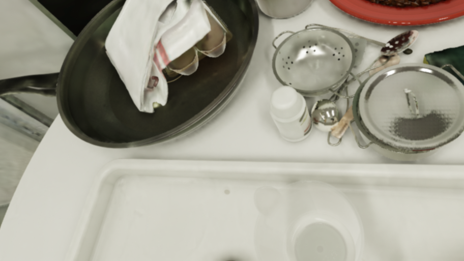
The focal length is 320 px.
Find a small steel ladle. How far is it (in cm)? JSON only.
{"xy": [319, 116], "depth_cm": 36.1}
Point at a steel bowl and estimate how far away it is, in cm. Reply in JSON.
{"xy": [321, 74], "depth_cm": 40.6}
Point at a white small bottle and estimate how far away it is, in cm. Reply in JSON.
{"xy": [291, 127], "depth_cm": 34.9}
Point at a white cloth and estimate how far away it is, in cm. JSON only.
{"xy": [150, 45], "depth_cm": 41.2}
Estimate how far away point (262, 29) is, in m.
0.487
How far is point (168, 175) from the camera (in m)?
0.394
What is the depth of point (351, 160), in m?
0.351
